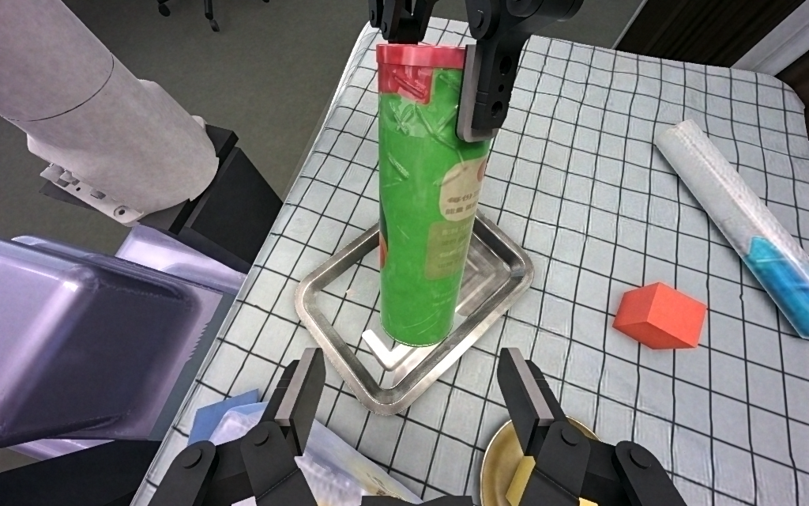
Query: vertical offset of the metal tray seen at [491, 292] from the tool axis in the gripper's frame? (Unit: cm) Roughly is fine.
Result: Down by 8 centimeters
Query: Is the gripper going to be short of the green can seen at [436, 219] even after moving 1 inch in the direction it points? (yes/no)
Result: Yes
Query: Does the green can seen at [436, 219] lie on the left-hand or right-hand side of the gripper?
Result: Right
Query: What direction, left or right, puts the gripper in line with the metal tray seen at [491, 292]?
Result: Right
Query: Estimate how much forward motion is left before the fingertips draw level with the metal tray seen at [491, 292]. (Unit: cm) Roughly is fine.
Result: About 18 centimeters
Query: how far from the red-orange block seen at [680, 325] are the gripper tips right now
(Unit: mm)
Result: About 305 millimeters
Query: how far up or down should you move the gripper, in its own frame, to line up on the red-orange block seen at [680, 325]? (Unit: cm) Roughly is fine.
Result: Down by 8 centimeters
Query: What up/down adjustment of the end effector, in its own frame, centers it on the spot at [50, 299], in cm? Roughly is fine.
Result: Down by 8 centimeters
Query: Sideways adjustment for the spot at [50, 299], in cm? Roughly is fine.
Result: Left by 40 centimeters
